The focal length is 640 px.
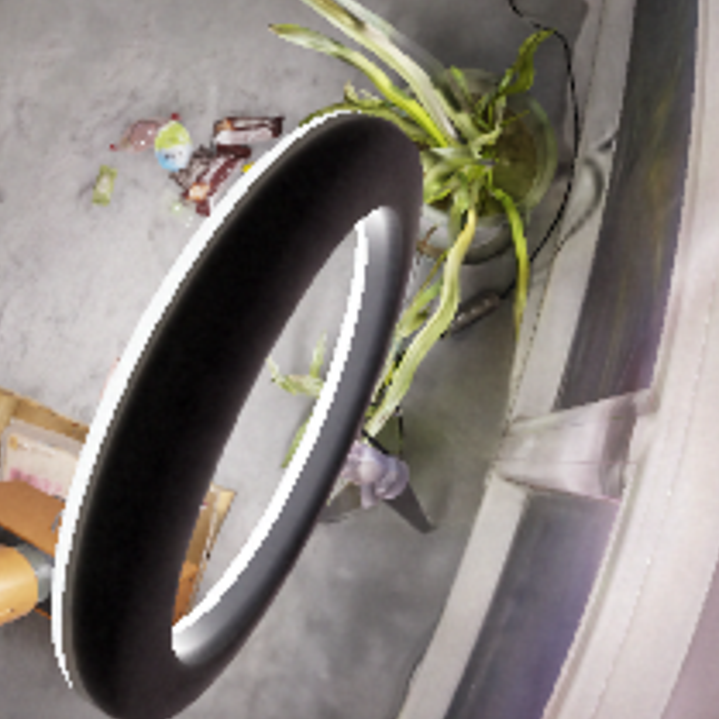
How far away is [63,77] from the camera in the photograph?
0.67 meters

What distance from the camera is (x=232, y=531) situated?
23.49 inches

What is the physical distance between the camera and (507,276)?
0.63 m

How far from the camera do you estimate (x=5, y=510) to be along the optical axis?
0.37 m

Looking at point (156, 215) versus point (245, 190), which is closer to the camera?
point (245, 190)

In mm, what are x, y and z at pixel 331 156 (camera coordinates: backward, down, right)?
(-164, -54, -7)

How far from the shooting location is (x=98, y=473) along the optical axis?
0.430 ft

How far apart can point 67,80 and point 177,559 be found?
0.72 m

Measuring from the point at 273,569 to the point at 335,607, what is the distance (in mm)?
300

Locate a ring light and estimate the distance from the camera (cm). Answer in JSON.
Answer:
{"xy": [307, 177], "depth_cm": 15.6}

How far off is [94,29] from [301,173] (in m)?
0.72

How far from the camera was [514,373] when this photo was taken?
0.61m

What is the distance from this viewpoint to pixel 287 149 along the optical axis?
0.16m

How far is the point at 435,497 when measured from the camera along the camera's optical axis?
60.0 cm

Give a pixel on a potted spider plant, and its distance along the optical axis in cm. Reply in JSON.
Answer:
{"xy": [445, 125], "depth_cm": 45.1}

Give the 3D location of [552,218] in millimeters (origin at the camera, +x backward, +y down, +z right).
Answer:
(-639, -143, 203)

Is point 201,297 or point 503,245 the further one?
point 503,245

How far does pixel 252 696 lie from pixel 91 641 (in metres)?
0.51

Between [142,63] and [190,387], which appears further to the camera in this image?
[142,63]
